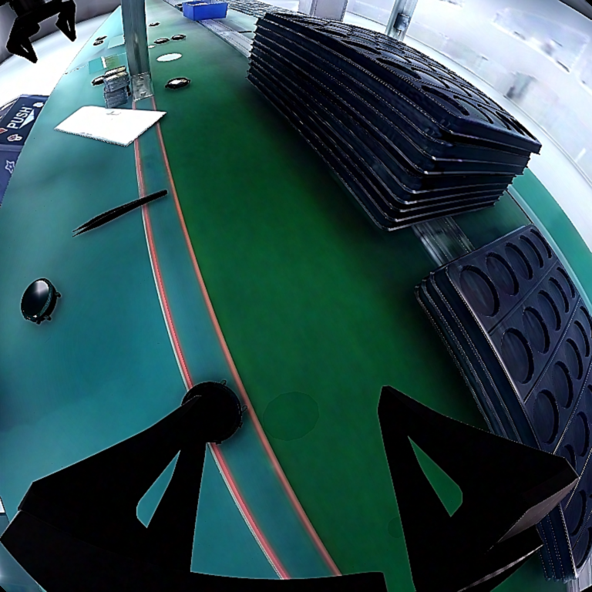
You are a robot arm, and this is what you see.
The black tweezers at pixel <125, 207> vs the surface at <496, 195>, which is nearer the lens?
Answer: black tweezers at pixel <125, 207>
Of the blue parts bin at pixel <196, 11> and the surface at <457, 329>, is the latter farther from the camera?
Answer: no
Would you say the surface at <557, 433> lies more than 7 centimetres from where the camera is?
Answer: yes
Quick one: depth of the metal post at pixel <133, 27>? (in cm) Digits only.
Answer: 27.5
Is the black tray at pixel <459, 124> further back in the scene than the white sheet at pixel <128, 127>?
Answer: no
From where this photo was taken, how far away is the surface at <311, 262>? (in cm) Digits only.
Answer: 27.1
